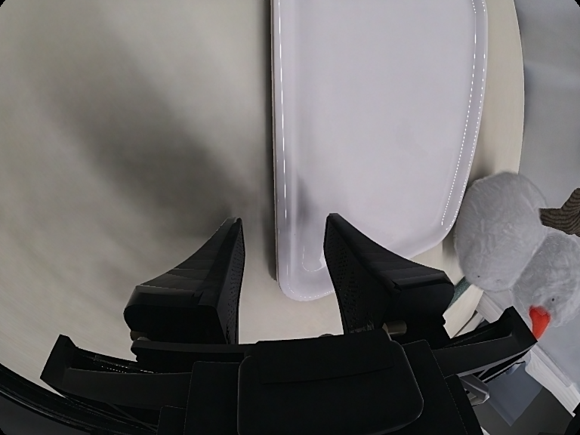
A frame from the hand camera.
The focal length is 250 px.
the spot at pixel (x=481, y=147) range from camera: 0.21 metres
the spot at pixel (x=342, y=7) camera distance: 0.09 metres
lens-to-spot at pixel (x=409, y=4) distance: 0.10 metres
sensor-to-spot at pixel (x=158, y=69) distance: 0.08 metres
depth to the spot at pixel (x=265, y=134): 0.11 metres
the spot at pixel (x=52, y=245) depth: 0.09 metres
